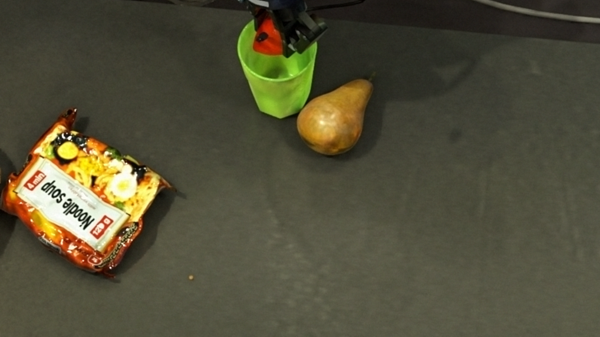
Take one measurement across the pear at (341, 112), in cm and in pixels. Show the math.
Physical span ≈ 6.3 cm
Endpoints: (332, 91), (355, 142)
Apparent span = √((355 - 332)² + (142 - 91)²) = 56 px
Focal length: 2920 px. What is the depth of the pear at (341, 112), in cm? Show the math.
Depth = focal length × physical span / apparent span = 2920 × 6.3 / 56 = 328.5 cm
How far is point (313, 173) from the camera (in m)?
3.247
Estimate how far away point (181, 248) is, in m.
3.202
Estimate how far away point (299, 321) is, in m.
3.159
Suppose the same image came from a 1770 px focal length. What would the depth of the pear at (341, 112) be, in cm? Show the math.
Depth = focal length × physical span / apparent span = 1770 × 6.3 / 56 = 199.1 cm
